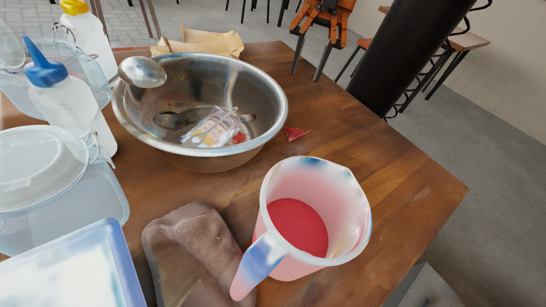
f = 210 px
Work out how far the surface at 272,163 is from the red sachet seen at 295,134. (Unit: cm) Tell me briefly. ~8.4 centimetres
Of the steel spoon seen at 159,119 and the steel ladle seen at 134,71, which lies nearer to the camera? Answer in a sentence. That's the steel ladle.
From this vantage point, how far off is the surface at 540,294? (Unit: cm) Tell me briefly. Around 104.1 centimetres.
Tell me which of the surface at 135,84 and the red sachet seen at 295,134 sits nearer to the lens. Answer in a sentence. It's the surface at 135,84.
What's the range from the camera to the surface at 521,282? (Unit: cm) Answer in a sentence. It's roughly 106.1 centimetres from the lens.
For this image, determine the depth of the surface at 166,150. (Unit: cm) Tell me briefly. Close to 24.1 centimetres.
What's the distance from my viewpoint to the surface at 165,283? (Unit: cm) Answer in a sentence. The depth is 22.4 centimetres.
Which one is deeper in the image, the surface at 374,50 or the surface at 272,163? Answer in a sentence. It would be the surface at 374,50.
